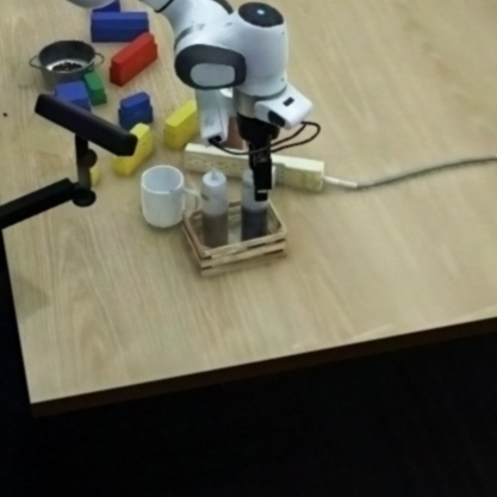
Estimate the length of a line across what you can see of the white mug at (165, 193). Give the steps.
Physical size ≈ 9.6 cm
Edge pixels: (143, 211), (183, 180)
Apparent size = sqrt((183 - 143)^2 + (211 - 180)^2) = 51 px
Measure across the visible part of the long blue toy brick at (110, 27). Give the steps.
Physical size ≈ 12.7 cm
Edge pixels: (90, 27), (148, 27)
Apparent size = 148 - 90 = 58 px
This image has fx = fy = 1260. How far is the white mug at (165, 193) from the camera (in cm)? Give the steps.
Depth = focal length * physical size / apparent size = 1260 * 9.6 / 51 = 237.2 cm
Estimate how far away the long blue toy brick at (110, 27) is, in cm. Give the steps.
Depth = focal length * physical size / apparent size = 1260 * 12.7 / 58 = 275.9 cm
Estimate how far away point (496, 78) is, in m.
2.600
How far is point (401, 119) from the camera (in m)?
2.505
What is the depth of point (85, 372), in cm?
203.1
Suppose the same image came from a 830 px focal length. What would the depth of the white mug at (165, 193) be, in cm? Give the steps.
Depth = focal length * physical size / apparent size = 830 * 9.6 / 51 = 156.2 cm
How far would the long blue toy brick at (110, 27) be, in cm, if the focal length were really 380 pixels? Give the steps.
Depth = focal length * physical size / apparent size = 380 * 12.7 / 58 = 83.2 cm
